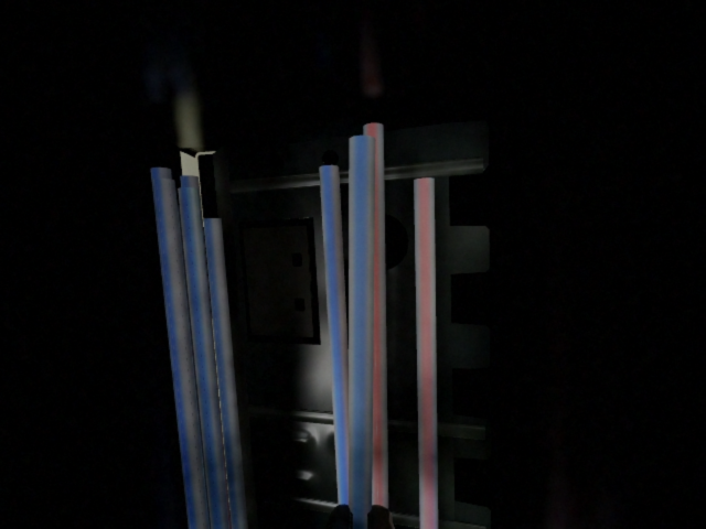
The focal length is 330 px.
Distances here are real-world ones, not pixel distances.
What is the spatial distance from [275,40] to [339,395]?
0.302 feet

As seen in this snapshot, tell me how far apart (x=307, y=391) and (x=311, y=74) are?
0.093 m

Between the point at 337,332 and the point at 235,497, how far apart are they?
0.242ft

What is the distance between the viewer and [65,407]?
74 millimetres

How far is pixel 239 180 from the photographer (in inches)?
4.25

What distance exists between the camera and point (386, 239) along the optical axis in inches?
4.50

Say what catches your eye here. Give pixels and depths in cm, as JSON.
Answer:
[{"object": "blue-striped drinking straw", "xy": [215, 460], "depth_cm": 11.0}, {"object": "red striped tube", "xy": [424, 228], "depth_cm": 9.0}, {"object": "blue striped tube", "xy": [357, 235], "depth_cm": 7.0}]

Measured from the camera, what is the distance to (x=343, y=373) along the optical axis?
0.101 metres

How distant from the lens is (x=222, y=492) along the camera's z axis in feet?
0.369

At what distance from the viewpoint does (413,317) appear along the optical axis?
0.099 m

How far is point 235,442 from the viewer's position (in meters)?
0.115

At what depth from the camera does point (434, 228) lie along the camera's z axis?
0.091 meters

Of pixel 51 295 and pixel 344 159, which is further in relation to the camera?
pixel 344 159

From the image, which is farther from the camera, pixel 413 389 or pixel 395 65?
pixel 413 389

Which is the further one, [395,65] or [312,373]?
[312,373]

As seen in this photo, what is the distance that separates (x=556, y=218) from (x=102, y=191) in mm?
108

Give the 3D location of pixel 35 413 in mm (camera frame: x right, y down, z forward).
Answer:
(-65, 31, 67)

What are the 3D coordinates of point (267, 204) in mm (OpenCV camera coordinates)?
(-28, -20, 107)
